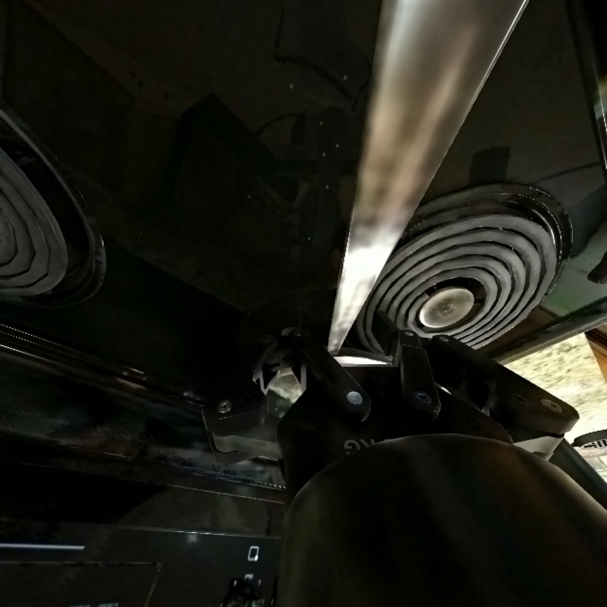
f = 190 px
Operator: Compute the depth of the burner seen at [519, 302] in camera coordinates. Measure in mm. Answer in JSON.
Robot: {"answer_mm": 202}
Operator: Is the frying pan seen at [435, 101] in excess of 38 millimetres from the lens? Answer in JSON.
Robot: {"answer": true}
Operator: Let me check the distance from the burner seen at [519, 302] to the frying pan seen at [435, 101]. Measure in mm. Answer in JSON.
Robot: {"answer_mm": 250}
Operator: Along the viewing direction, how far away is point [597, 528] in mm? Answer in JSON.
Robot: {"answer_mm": 28}
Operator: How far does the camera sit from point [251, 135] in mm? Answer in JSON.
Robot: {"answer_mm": 135}
